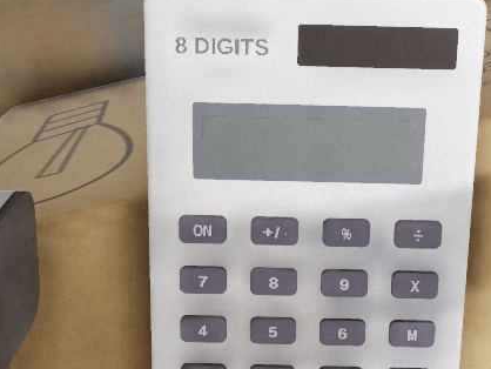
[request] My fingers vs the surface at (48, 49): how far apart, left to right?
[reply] Left: 7 centimetres
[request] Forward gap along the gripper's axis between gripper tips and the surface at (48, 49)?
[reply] 10 centimetres
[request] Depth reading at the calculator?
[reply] 16 centimetres
